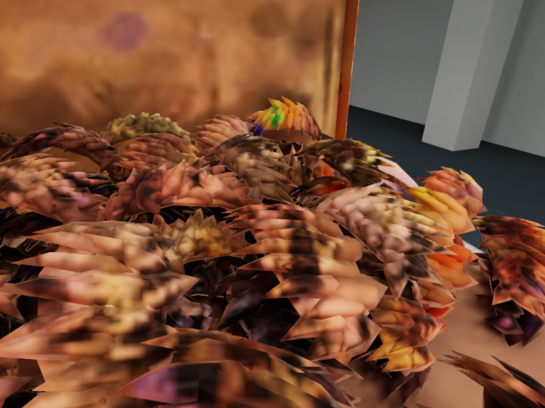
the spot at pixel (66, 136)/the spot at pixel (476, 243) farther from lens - The spot at pixel (476, 243).
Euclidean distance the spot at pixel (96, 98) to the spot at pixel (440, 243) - 22.2 cm.
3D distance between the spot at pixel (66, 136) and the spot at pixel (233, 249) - 10.0 cm.
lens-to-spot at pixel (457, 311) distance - 16.7 cm.
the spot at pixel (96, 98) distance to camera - 22.1 cm.
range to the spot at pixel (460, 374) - 13.4 cm.
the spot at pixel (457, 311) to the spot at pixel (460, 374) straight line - 4.0 cm.
